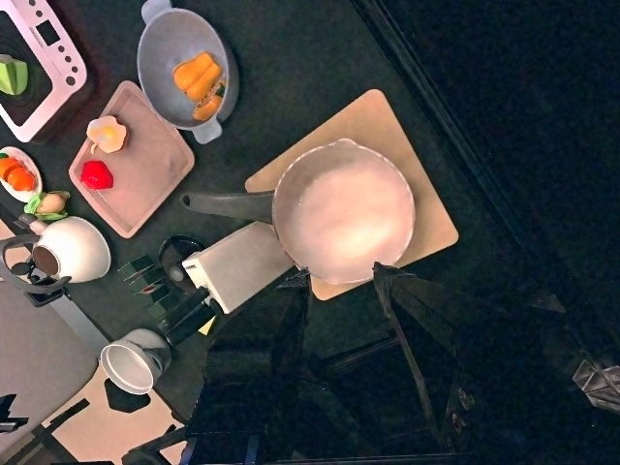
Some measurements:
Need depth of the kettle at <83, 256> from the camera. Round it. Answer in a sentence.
In this image, the depth of the kettle at <83, 256> is roughly 42 cm.
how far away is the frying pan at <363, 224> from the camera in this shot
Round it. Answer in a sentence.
The photo places the frying pan at <363, 224> at a depth of 23 cm.
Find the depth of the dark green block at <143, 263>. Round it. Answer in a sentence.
The distance from the camera to the dark green block at <143, 263> is 43 cm.
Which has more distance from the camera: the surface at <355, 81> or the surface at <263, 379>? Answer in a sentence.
Of the surface at <263, 379> and the surface at <355, 81>, the camera is farther from the surface at <355, 81>.
